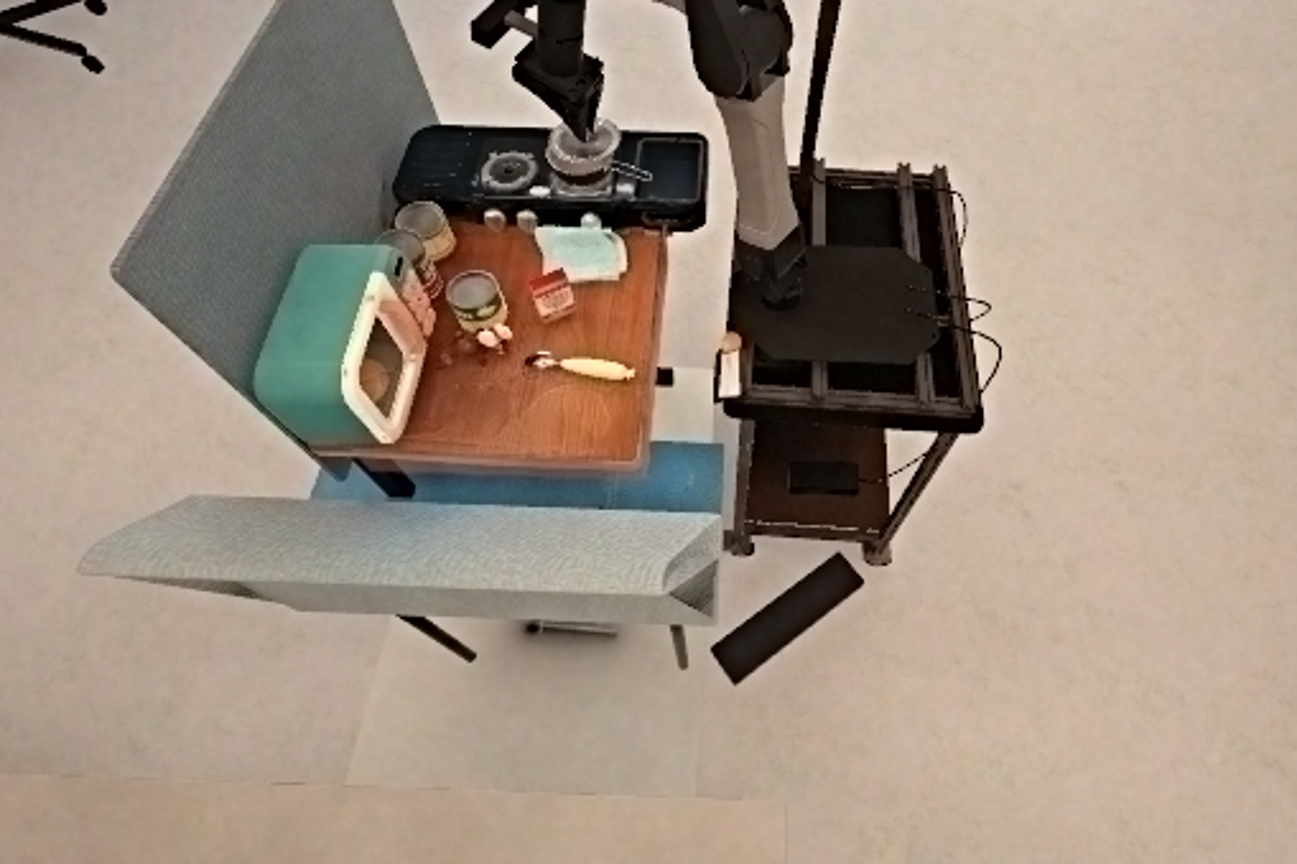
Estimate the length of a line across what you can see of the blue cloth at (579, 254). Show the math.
True span ≈ 12.0 cm
Endpoints: (543, 254), (626, 254)
Span in pixels = 626 - 543 = 83 px
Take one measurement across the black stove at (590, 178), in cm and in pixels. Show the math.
True span ≈ 46.7 cm
Endpoints: (397, 172), (707, 182)
Span in pixels = √((707 - 397)² + (182 - 172)²) = 310 px
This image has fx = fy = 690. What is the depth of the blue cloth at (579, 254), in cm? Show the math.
Depth = focal length × true span / span in pixels = 690 × 12.0 / 83 = 99.8 cm
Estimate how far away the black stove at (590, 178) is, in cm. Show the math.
Depth = focal length × true span / span in pixels = 690 × 46.7 / 310 = 103.9 cm
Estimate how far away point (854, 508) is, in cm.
138.1
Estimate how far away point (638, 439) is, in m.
0.867
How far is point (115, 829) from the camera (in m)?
0.620
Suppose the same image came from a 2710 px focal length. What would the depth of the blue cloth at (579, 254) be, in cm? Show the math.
Depth = focal length × true span / span in pixels = 2710 × 12.0 / 83 = 391.8 cm
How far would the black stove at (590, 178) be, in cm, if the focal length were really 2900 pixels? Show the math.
Depth = focal length × true span / span in pixels = 2900 × 46.7 / 310 = 436.9 cm
